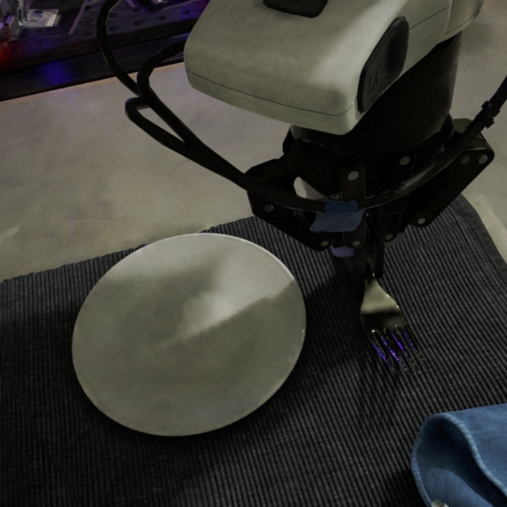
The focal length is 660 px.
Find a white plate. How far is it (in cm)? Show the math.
Location: (237, 319)
Endpoints: (75, 372), (302, 296)
Size in the image = sqrt((302 - 75)^2 + (372 - 296)^2) = 239 px
Real size: about 13.9 cm
Depth = focal length * real size / size in the image = 660 * 13.9 / 239 = 38.4 cm
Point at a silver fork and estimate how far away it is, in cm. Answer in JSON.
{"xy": [371, 307], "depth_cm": 39.0}
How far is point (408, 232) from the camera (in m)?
0.43
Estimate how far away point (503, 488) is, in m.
0.28
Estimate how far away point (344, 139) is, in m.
0.28
